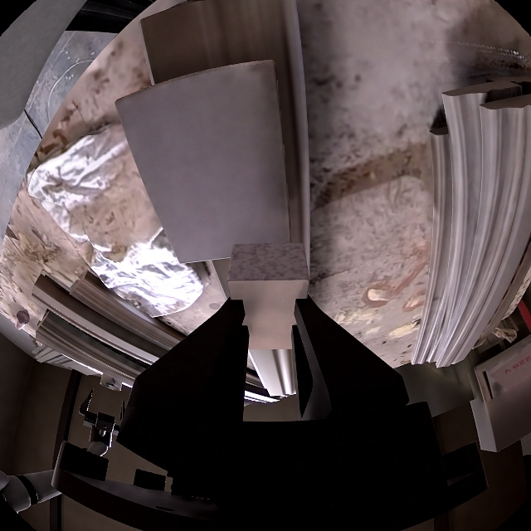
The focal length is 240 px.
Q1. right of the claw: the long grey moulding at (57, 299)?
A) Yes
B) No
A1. B

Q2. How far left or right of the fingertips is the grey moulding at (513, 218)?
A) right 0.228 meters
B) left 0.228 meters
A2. A

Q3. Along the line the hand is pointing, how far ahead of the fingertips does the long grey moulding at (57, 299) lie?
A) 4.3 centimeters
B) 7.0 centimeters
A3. B

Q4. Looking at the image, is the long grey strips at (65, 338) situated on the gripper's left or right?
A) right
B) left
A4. B

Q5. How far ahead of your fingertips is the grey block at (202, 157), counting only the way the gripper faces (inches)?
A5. 0.6 inches

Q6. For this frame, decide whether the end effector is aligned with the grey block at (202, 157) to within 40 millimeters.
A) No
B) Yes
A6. A

